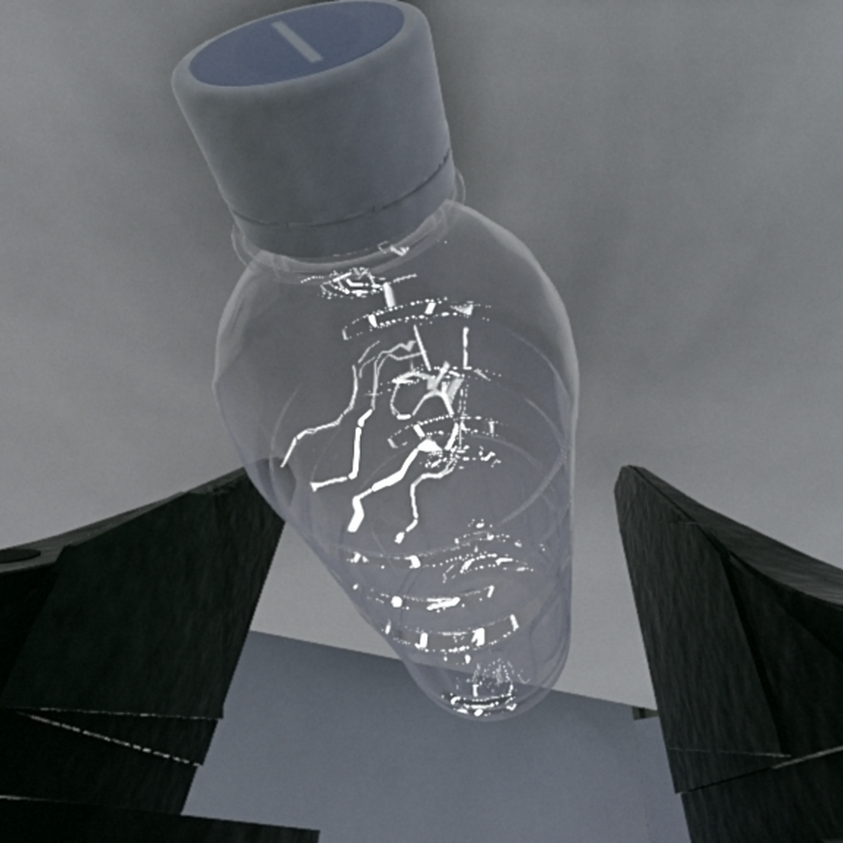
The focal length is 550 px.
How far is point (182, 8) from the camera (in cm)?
8.7
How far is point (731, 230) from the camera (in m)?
0.114
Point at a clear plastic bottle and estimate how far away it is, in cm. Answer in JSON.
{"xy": [473, 422], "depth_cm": 7.5}
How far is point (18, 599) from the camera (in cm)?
6.7
